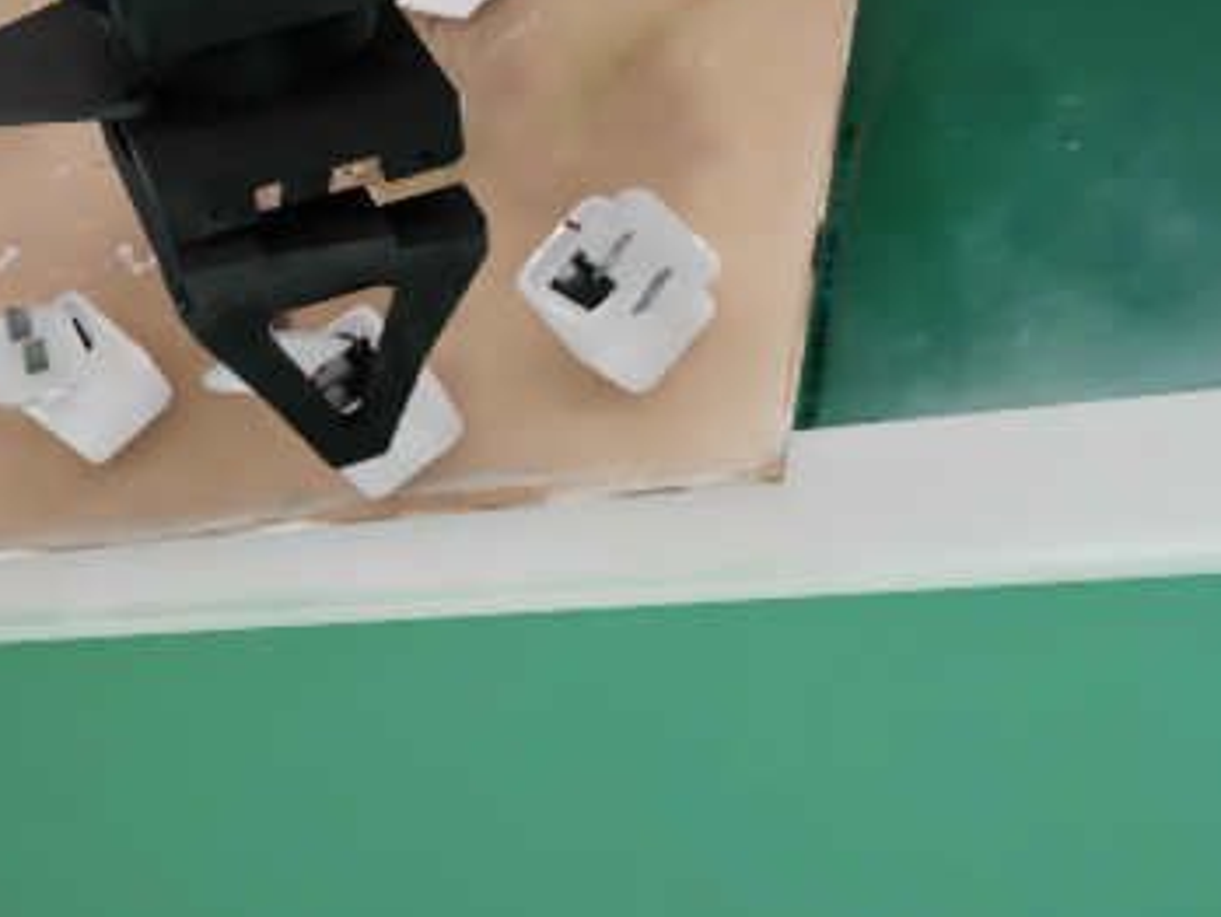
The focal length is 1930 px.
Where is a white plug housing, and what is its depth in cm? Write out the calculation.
Location: (120, 400)
Endpoints: (28, 409), (111, 325)
Span in pixels = sqrt((111 - 28)^2 + (409 - 325)^2) = 118 px
Actual span ≈ 3.3 cm
Depth = focal length * actual span / span in pixels = 1930 * 3.3 / 118 = 54.0 cm
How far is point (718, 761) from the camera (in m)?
0.43
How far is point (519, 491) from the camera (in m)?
0.48
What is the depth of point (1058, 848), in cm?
39.0
